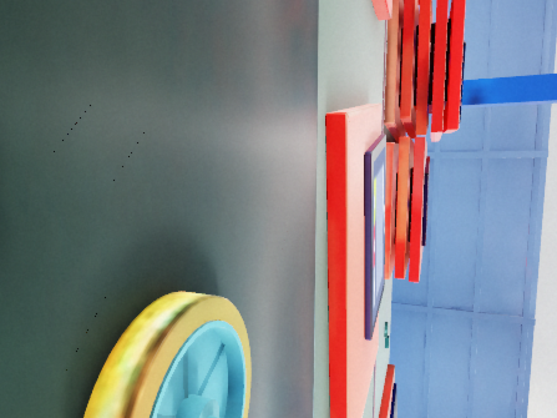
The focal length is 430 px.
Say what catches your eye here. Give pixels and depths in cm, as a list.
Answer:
- tablet (374, 181): 53.3 cm
- red slab (424, 35): 84.9 cm

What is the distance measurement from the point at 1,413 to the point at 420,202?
0.880 meters

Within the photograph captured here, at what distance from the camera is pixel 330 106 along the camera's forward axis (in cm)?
42.9

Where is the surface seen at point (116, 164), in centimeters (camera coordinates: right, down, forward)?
(-5.3, -1.5, 13.7)

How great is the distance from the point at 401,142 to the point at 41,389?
0.865m

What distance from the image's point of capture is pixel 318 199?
0.395 meters

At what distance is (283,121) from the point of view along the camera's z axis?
0.294 meters

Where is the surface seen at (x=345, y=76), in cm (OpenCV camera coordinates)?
(7.4, -14.8, 49.5)

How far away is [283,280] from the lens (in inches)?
12.08

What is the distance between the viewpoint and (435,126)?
0.838 meters

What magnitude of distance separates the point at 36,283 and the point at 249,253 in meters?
0.146

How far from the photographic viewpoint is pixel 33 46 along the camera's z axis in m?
0.106

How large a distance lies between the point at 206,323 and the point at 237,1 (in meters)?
0.159

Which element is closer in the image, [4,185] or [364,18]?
[4,185]

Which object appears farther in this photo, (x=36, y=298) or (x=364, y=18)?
(x=364, y=18)

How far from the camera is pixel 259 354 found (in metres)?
0.267

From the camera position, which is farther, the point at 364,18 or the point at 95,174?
the point at 364,18

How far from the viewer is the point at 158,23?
0.156 m
